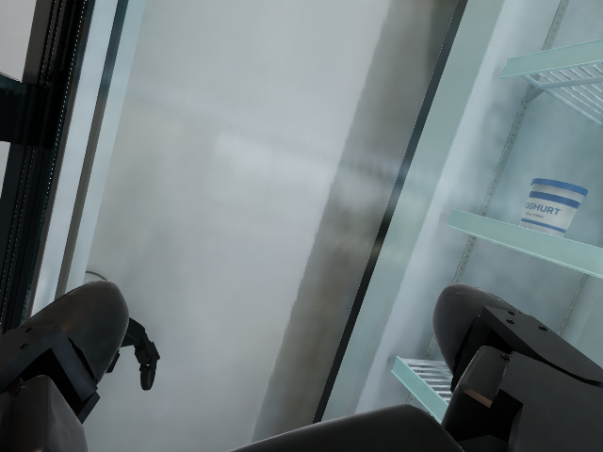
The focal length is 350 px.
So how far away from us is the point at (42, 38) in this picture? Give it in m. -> 0.250 m
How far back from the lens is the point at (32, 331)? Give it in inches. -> 3.3 in
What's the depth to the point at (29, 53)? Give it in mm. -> 259 mm
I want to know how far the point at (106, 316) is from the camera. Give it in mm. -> 102 mm
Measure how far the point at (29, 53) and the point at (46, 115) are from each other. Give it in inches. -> 2.2 in
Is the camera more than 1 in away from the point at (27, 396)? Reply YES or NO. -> YES
